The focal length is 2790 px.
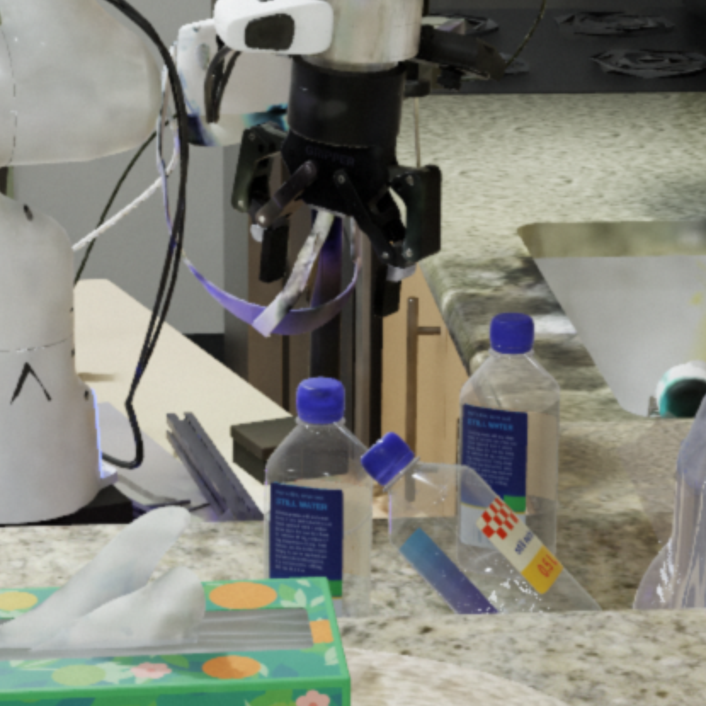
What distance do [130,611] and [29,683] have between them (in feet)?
0.208

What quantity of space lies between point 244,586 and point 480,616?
0.846 feet

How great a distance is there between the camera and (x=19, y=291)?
2.188m

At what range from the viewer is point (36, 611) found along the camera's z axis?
49.99 inches

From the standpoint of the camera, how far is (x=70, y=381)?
88.48 inches

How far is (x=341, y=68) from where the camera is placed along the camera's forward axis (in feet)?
5.810

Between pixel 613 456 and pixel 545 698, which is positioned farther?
pixel 613 456

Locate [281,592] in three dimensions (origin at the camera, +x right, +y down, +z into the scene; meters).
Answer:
(-0.034, 0.114, 1.328)

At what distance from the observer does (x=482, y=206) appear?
2.952m

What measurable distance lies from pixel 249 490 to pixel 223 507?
12.4cm

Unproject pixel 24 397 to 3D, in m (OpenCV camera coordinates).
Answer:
(-0.261, 0.035, 2.214)

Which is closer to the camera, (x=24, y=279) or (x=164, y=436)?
(x=24, y=279)

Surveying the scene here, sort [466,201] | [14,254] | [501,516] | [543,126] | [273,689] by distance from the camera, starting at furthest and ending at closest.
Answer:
[543,126] → [466,201] → [14,254] → [501,516] → [273,689]

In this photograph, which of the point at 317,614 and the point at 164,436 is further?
the point at 164,436

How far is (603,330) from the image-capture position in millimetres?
2938

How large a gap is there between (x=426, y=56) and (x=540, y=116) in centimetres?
156.4

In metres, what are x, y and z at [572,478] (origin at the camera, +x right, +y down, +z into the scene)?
(0.168, 0.096, 2.131)

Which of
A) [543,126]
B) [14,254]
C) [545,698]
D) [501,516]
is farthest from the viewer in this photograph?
[543,126]

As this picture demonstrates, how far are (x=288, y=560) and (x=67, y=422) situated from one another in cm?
52.4

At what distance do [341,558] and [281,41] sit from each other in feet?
1.075

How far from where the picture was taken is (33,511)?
7.315 ft

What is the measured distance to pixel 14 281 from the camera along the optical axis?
2.184 meters

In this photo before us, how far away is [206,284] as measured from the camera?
238.7 cm
